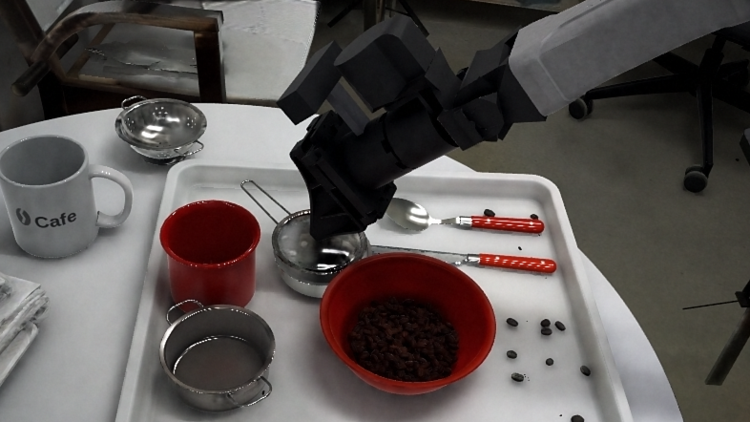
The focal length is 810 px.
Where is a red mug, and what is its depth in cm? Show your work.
Location: (218, 250)
Edges: (165, 251), (255, 254)
Size in pixels = √((255 - 165)² + (254 - 251)²) = 90 px
Real size ≈ 8.3 cm
Depth = focal length × real size / size in pixels = 810 × 8.3 / 90 = 74.7 cm
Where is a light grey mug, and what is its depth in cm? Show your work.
Location: (46, 173)
Edges: (51, 134), (84, 248)
Size in pixels = √((84 - 51)² + (248 - 134)²) = 119 px
Real size ≈ 11.8 cm
Depth = focal length × real size / size in pixels = 810 × 11.8 / 119 = 80.3 cm
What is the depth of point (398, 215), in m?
0.92
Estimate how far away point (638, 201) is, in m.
2.19
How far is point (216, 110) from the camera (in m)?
1.04
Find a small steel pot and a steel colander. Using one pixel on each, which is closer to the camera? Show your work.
Small steel pot: pixel (240, 355), depth ≈ 75.7 cm
Steel colander: pixel (182, 135), depth ≈ 97.7 cm
Comparison: 75.7 < 97.7
Closer: small steel pot
